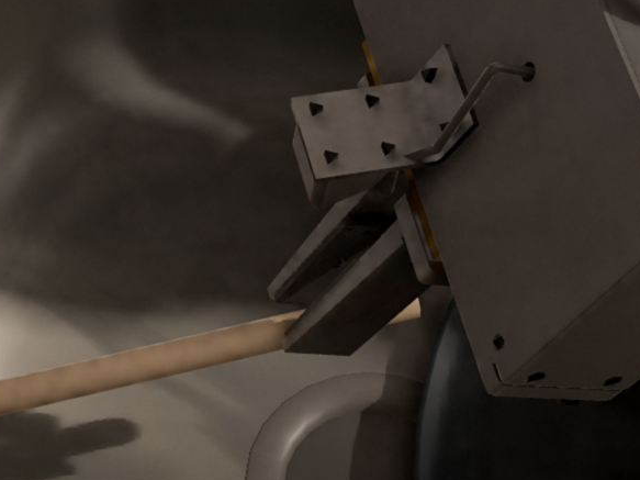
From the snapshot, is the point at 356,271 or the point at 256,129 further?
the point at 256,129

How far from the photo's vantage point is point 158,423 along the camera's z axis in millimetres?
669

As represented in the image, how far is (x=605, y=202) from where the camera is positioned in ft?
1.490

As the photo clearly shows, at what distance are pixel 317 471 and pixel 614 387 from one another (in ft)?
0.609

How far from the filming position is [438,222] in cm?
50.8

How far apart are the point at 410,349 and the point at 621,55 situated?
0.828 feet

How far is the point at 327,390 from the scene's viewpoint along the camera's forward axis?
0.678 metres

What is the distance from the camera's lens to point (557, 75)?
18.61 inches

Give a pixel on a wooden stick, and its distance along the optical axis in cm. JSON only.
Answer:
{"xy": [62, 381], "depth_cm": 58.2}

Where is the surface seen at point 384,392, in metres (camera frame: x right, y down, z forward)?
(0.023, 0.055, 0.677)

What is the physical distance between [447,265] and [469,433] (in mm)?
170

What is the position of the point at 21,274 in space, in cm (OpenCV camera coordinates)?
(-11.1, 1.3, 70.4)

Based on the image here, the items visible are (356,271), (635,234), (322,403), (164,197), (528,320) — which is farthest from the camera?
(164,197)

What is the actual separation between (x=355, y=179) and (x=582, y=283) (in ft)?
0.264

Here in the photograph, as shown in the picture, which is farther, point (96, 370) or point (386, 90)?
point (96, 370)

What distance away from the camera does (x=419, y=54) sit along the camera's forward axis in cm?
52.1

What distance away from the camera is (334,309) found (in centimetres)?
56.4

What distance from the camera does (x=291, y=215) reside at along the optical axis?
0.723 meters
